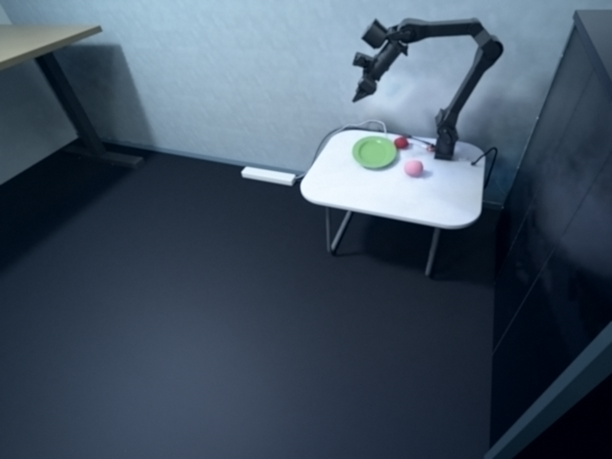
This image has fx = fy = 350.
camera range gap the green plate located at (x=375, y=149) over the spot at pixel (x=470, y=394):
36.6 cm
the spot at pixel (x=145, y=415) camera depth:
103.9 cm
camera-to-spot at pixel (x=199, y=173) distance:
198.0 cm
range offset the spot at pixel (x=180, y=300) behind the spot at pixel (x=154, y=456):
38.1 cm
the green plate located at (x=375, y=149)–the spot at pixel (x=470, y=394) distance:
89.1 cm
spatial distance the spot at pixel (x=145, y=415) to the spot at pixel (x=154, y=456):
12.3 cm
